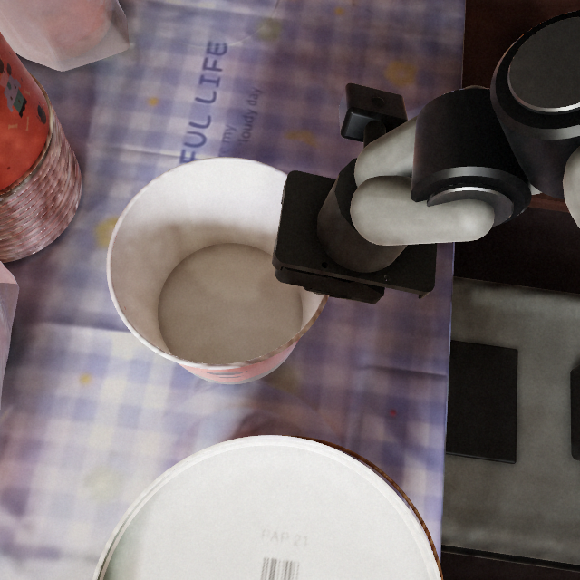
Can you see whether point (524,478) or the paper bucket at (223,288) is farther from the camera?
=> point (524,478)
Check if point (109,76) is closer to camera than point (491,55).
=> yes
I need to know which of point (214,520) and point (553,217) is farther from the camera.
=> point (553,217)
Estimate how far from the lens point (43,117) is. Answer in centimeters.
=> 61.5 cm
i need the depth for point (250,467)
Answer in centimeters.
=> 27.7 cm
